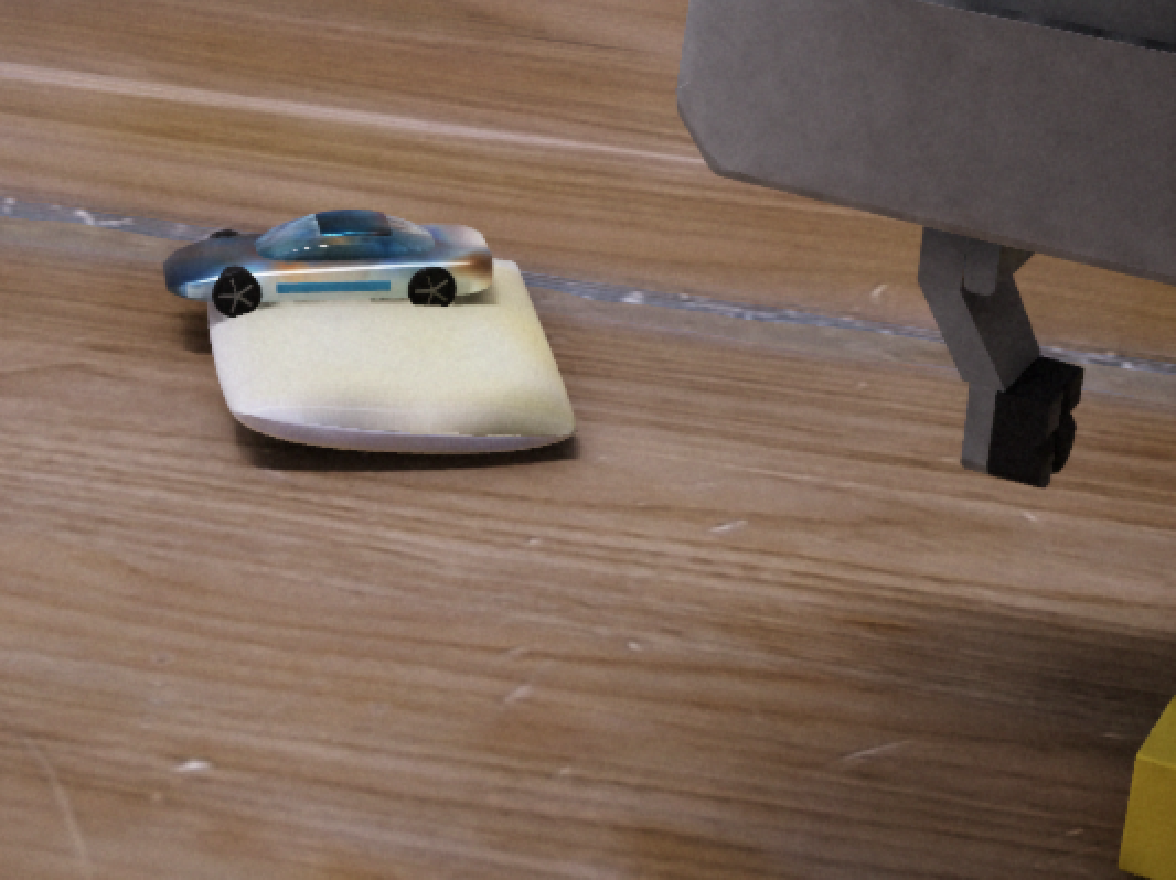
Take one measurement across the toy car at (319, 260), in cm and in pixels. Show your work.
True size ≈ 7.7 cm
Edges: (163, 269), (489, 252)
Size in the image = √((489 − 163)² + (269 − 252)²) = 326 px
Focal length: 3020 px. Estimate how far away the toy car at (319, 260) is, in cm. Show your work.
Depth = focal length × true size ÷ size in the image = 3020 × 7.7 ÷ 326 = 71.3 cm
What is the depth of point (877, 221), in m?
0.798
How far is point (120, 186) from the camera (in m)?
0.800
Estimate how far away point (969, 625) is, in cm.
61.3
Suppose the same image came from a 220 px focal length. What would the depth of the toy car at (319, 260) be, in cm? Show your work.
Depth = focal length × true size ÷ size in the image = 220 × 7.7 ÷ 326 = 5.2 cm
